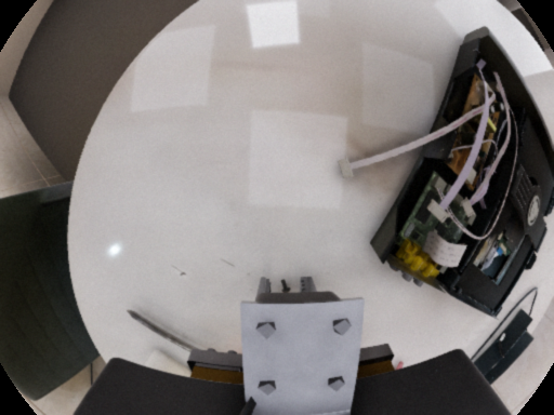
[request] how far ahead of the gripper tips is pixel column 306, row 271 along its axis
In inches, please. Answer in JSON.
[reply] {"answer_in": 0.6}
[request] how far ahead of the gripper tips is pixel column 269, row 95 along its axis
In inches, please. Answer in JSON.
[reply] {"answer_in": 0.6}
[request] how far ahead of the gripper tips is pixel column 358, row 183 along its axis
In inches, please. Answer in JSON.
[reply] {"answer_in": 0.6}
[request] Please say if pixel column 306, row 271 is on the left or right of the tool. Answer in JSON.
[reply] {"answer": "right"}
